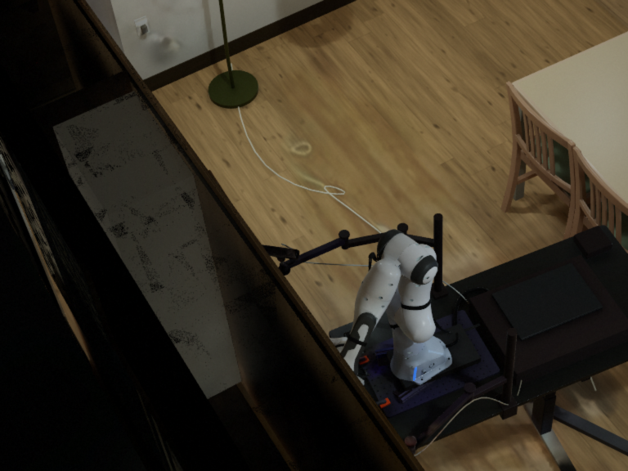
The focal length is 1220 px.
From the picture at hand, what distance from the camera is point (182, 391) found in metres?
2.916

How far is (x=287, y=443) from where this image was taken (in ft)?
11.816

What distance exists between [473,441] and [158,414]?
6.323ft

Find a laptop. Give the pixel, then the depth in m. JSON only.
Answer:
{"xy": [532, 298], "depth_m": 4.530}

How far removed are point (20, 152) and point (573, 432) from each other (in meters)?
2.680

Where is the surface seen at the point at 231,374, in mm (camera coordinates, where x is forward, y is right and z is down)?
(3776, -258, 430)

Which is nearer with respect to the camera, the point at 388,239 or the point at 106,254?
the point at 106,254

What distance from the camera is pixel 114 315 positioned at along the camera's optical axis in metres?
3.600

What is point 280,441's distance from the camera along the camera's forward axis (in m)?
3.704

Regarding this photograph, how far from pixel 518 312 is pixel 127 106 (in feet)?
6.161

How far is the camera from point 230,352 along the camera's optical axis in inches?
145.34

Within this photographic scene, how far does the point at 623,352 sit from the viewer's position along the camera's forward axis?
14.670ft

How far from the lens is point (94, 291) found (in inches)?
149.05

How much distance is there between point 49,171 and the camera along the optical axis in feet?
11.243

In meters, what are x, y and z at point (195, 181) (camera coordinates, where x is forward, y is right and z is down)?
(3.099, -0.303, -0.139)

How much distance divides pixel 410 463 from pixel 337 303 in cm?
329.8

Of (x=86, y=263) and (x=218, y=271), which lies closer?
(x=218, y=271)

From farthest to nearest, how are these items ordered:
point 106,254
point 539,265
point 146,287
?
point 539,265
point 146,287
point 106,254
